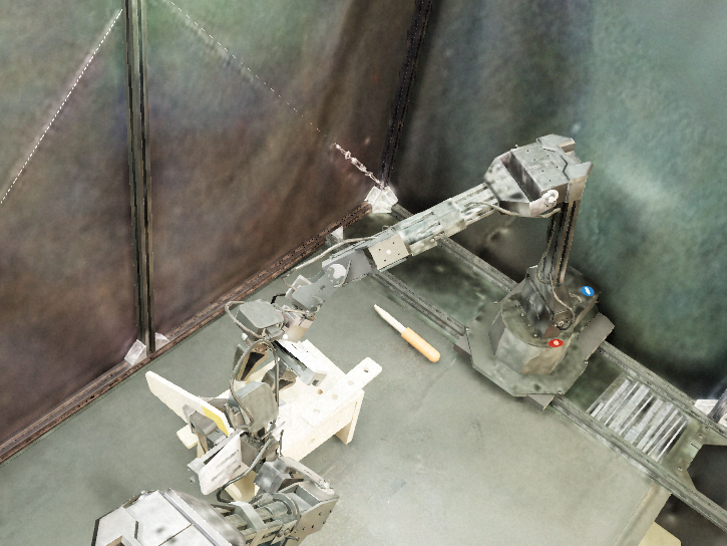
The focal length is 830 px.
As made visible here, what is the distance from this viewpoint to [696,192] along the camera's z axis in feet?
4.240

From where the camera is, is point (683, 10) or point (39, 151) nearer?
point (39, 151)

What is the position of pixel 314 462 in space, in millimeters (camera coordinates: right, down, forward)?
(-75, 287, 1258)

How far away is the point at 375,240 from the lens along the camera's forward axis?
1092 millimetres

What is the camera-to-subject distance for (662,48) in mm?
1203

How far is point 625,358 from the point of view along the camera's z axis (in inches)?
58.81

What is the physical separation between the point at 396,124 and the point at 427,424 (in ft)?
1.867

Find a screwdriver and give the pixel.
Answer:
(429, 349)

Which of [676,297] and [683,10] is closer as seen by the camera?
[683,10]

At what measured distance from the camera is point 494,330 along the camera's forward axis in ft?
4.669

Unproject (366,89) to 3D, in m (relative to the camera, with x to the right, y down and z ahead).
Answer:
(0.005, -0.318, 1.444)

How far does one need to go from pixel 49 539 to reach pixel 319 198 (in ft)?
2.399

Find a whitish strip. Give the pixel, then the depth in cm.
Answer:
(354, 375), 121.5 cm

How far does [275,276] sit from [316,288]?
425 millimetres

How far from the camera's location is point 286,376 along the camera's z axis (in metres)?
1.119

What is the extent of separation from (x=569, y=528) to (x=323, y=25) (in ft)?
2.746

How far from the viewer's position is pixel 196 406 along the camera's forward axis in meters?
1.067

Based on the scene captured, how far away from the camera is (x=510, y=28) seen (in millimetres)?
1325

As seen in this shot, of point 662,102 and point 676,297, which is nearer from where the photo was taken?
point 662,102
